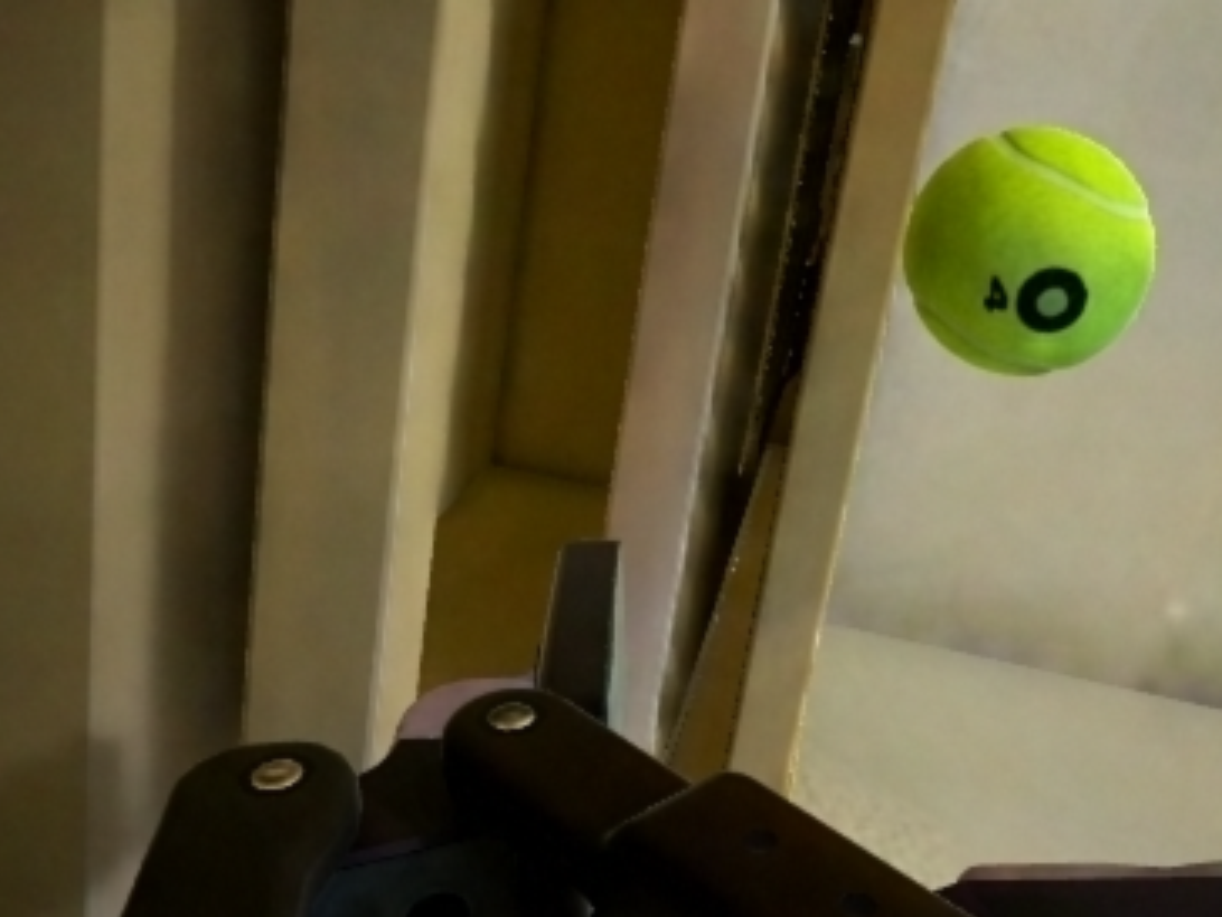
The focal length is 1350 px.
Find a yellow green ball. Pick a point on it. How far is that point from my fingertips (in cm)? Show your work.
Where the fingertips would meet: pixel (968, 553), depth ≈ 17.3 cm
Yellow green ball: pixel (1062, 263), depth ≈ 33.6 cm
Ahead = object depth − fingertip depth = 33.6 − 17.3 = 16.3 cm
Right of the fingertips ≈ 5.2 cm
Down from the fingertips ≈ -6.3 cm
Straight-line distance = √(ahead² + right² + down²) = √(16.3² + 5.2² + (-6.3)²) = 18.2 cm
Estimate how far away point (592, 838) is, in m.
0.098
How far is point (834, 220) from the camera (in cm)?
34.6
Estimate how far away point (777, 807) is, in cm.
9.4
